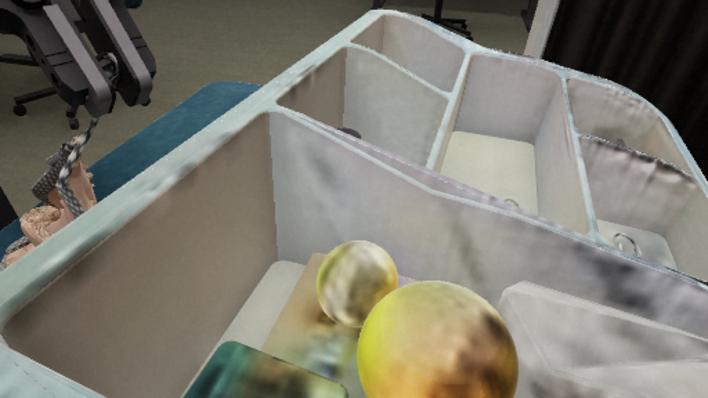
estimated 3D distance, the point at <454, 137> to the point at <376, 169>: 12.4 centimetres
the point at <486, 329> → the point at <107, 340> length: 7.1 centimetres
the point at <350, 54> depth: 16.7 centimetres
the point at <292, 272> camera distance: 14.6 centimetres
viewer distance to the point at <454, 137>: 22.8 centimetres
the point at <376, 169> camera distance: 11.7 centimetres
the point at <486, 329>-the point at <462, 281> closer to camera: The point at <486, 329>
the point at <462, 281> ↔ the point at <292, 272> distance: 5.6 centimetres
